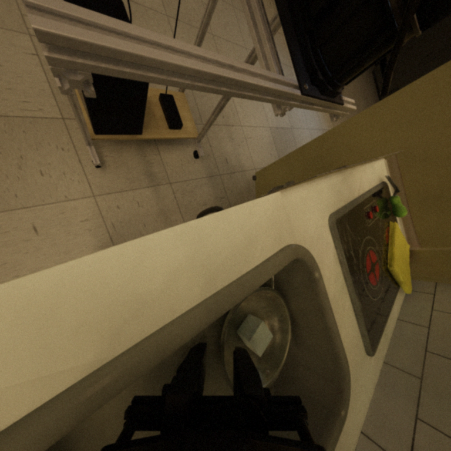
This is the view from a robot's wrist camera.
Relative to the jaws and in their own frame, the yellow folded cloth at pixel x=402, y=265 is 33.7 cm right, 5.8 cm up and 15.6 cm forward.
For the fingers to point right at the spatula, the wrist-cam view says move up.
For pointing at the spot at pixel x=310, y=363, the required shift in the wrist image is down.
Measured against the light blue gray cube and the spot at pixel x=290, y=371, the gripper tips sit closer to the light blue gray cube.
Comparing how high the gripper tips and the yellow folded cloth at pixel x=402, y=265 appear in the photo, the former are lower.
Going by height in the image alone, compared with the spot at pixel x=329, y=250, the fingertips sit lower.
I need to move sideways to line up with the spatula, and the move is 34.2 cm right.
